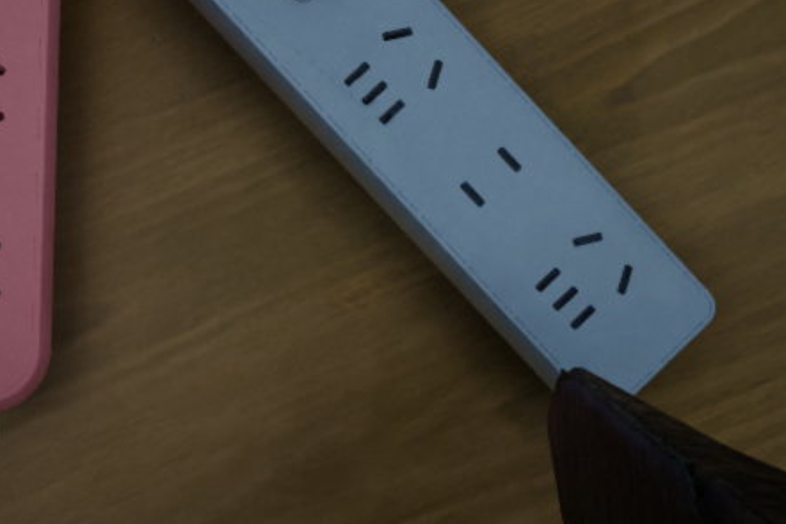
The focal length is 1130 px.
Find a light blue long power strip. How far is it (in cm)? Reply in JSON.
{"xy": [491, 153], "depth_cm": 28.0}
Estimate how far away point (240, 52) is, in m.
0.298
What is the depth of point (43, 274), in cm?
27.1
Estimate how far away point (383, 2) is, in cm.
27.9
